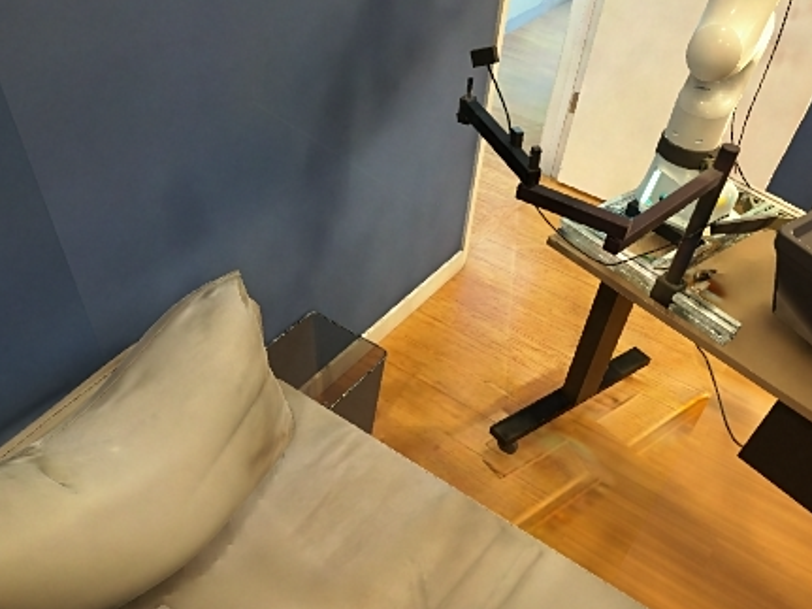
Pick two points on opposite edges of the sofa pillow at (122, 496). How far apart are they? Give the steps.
Actual size ≈ 30.1 cm
Edge pixels: (64, 422), (180, 569)
Apparent size = √((180 − 64)² + (569 − 422)²) = 187 px
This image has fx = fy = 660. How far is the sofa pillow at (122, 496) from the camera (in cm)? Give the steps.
Distance from the camera = focal length × actual size ÷ apparent size = 660 × 30.1 ÷ 187 = 106.2 cm
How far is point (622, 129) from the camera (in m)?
2.671
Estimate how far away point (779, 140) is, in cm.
235.8
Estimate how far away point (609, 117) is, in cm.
267.7
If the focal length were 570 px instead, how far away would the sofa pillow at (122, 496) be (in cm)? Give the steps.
Distance from the camera = focal length × actual size ÷ apparent size = 570 × 30.1 ÷ 187 = 91.7 cm
